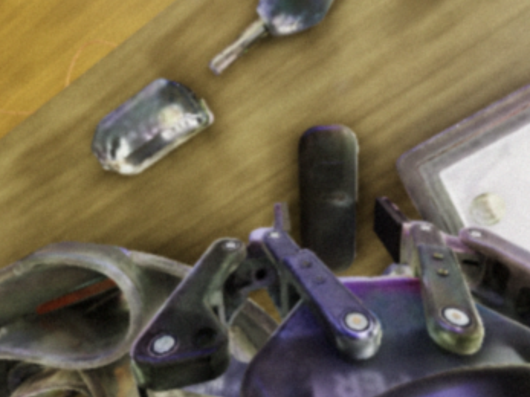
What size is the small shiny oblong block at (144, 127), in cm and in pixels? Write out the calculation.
Real size ~ 7.0 cm
Edges: (97, 159), (196, 93)
Size in the image = sqrt((196 - 97)**2 + (159 - 93)**2) = 119 px
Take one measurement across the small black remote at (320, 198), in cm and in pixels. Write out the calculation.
Real size ~ 3.5 cm
Edges: (298, 198), (357, 198)
Size in the image = 357 - 298 = 59 px
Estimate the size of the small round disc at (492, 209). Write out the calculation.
Real size ~ 2.1 cm
Edges: (469, 209), (505, 209)
Size in the image = 505 - 469 = 36 px
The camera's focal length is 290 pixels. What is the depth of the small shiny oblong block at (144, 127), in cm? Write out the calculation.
Distance = focal length * real size / size in the image = 290 * 7.0 / 119 = 17.1 cm
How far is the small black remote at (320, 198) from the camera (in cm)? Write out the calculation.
Distance = focal length * real size / size in the image = 290 * 3.5 / 59 = 17.2 cm
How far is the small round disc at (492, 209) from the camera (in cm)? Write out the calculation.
Distance = focal length * real size / size in the image = 290 * 2.1 / 36 = 16.9 cm
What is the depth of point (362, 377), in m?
0.07
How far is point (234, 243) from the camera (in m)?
0.12
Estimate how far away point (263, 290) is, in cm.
19.5
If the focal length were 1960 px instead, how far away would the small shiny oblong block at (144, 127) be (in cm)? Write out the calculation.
Distance = focal length * real size / size in the image = 1960 * 7.0 / 119 = 115.3 cm
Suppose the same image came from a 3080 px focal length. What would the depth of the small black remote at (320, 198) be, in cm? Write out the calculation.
Distance = focal length * real size / size in the image = 3080 * 3.5 / 59 = 182.7 cm
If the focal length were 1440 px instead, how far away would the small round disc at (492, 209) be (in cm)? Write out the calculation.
Distance = focal length * real size / size in the image = 1440 * 2.1 / 36 = 84.0 cm
